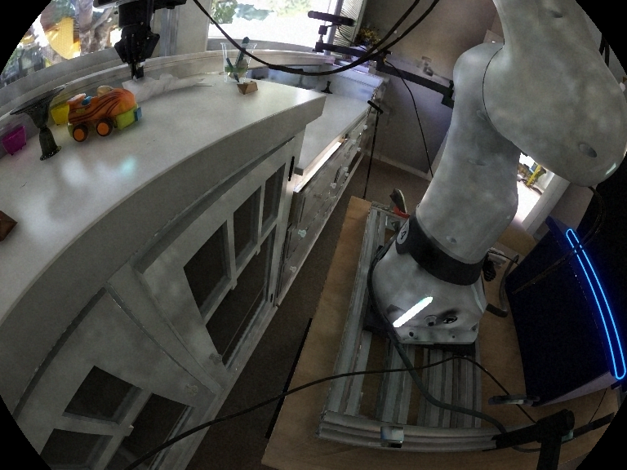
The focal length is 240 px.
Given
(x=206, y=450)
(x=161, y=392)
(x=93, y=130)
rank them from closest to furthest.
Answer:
(x=93, y=130), (x=161, y=392), (x=206, y=450)

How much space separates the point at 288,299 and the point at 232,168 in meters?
1.11

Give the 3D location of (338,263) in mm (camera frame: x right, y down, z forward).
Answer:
(48, 54, 462)

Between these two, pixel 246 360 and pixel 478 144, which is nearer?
pixel 478 144

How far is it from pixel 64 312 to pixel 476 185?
1.290 ft

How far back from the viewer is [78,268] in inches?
5.12

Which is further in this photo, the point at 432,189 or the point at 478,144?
the point at 432,189

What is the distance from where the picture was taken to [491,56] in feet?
0.46

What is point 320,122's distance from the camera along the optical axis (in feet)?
3.30

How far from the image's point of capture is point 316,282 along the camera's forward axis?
144.8 cm

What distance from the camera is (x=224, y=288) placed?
49.5 centimetres

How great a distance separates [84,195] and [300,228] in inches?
35.00

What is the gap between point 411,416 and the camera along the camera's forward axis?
10.60 inches

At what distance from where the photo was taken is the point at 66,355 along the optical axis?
13.2 cm

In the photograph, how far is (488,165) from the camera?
0.669 ft

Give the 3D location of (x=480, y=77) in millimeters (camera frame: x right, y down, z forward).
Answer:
(163, -153, 161)

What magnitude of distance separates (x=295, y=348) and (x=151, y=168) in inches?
44.65
